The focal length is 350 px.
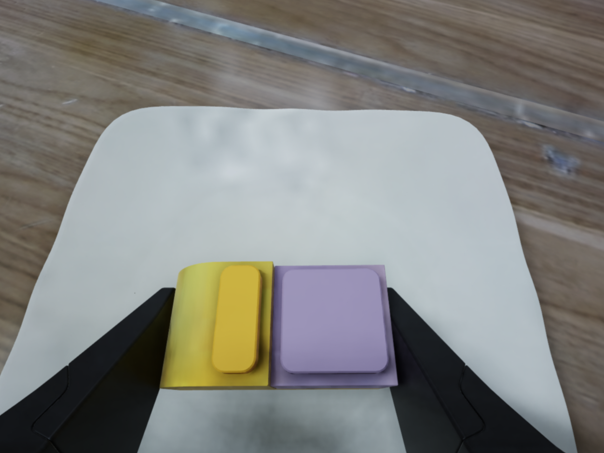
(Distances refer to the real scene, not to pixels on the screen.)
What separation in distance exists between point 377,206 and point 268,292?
0.102 m

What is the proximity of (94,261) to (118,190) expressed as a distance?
1.42 inches

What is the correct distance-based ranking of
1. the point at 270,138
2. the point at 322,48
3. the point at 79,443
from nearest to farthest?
the point at 79,443 < the point at 270,138 < the point at 322,48

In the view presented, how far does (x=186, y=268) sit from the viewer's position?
0.101 meters

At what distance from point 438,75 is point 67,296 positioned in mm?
249

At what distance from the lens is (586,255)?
0.573ft

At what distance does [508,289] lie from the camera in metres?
0.149

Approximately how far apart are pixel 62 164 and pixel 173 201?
0.261 feet

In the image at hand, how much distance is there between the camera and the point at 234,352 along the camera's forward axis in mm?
83

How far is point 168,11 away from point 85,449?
293 mm

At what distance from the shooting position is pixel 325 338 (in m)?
0.087

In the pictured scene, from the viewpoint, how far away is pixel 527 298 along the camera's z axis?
5.73 inches

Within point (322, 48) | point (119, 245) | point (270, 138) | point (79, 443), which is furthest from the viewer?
point (322, 48)

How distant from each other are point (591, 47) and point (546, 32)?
3.2 centimetres

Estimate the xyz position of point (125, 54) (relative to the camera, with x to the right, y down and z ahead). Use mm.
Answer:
(-124, -121, 244)

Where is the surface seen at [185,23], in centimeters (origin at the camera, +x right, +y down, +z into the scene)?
(-8.7, -15.1, 26.0)

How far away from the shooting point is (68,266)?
0.507 feet

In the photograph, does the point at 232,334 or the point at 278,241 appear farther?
the point at 278,241

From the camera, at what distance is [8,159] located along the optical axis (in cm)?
20.2

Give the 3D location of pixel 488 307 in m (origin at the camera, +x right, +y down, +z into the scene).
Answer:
(0.080, 0.035, 0.149)

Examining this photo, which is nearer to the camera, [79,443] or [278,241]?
[79,443]

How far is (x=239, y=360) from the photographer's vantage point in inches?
3.22

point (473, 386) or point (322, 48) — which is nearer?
point (473, 386)
